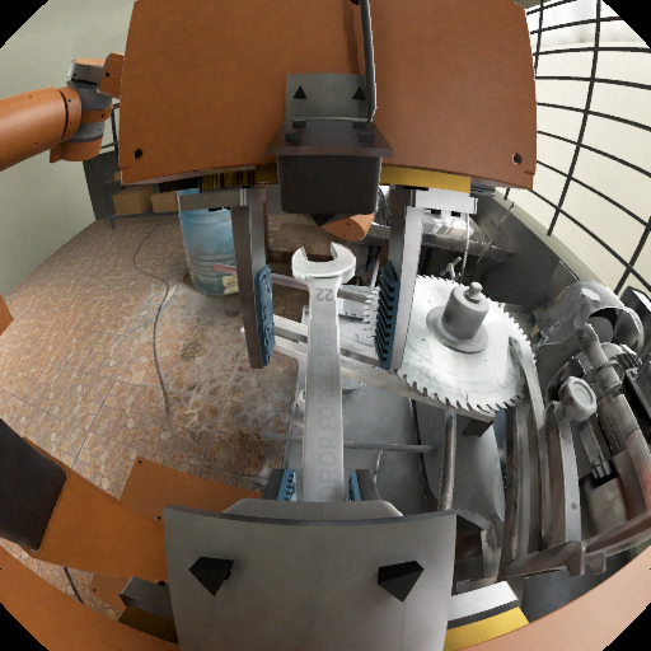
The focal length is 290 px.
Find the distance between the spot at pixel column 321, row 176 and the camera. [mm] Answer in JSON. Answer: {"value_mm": 60}
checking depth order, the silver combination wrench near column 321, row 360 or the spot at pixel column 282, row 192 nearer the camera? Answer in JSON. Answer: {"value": "spot at pixel column 282, row 192"}
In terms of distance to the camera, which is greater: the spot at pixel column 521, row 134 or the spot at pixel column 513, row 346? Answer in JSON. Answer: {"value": "spot at pixel column 513, row 346"}
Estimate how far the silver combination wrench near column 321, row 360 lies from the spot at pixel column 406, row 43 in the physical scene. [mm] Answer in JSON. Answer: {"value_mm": 142}
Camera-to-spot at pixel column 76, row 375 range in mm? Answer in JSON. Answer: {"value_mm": 1334}
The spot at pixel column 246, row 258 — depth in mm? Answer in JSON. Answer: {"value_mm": 107}
